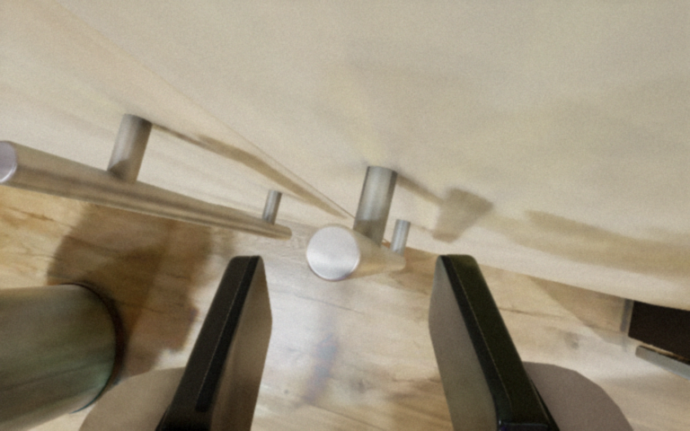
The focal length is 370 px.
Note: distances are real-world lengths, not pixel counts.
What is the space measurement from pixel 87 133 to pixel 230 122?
143mm

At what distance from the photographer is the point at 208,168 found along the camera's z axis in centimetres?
21.9

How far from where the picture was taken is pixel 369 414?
0.739m

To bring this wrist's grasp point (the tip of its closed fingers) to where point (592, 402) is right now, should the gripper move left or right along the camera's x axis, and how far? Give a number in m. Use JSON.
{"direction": "right", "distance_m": 0.033}

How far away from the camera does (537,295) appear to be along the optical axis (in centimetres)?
70.4

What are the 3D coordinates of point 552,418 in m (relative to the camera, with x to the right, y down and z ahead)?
(0.028, 0.027, 0.049)

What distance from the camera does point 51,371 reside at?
701 mm

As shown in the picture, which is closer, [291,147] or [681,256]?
[291,147]

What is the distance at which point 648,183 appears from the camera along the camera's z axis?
0.069m

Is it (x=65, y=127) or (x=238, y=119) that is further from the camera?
(x=65, y=127)

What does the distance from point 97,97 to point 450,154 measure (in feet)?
0.359

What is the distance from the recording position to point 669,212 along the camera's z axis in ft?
0.274

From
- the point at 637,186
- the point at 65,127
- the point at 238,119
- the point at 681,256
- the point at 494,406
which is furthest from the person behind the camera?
the point at 65,127

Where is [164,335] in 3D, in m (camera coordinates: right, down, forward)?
(-0.419, 0.279, 0.853)

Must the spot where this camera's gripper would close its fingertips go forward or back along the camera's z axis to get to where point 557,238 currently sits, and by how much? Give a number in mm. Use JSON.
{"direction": "forward", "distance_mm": 73}

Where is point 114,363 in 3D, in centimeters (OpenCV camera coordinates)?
(-53.0, 34.0, 84.4)

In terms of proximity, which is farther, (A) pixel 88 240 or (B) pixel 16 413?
(A) pixel 88 240

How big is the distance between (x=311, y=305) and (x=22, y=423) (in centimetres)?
57.0

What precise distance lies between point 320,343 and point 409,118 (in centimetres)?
77.0

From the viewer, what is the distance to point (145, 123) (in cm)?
13.0

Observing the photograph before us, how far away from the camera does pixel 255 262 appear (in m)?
0.074

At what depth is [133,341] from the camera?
0.868 meters

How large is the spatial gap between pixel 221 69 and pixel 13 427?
3.058 ft

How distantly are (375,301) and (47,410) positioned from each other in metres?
0.681

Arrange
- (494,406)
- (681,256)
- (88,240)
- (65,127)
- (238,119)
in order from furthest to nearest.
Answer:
1. (88,240)
2. (65,127)
3. (681,256)
4. (238,119)
5. (494,406)

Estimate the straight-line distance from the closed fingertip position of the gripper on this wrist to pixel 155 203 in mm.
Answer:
96

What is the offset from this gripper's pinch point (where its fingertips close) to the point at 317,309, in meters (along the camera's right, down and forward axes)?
(-0.060, 0.185, 0.704)
